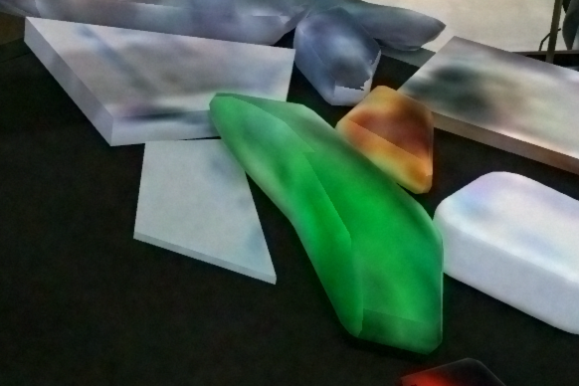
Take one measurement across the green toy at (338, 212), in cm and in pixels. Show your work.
True span ≈ 2.6 cm
Endpoints: (299, 238), (391, 179)
Span in pixels = √((391 - 299)² + (238 - 179)²) = 109 px
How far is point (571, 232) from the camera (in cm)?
24.5
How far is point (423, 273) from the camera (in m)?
0.217
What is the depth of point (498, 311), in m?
0.239
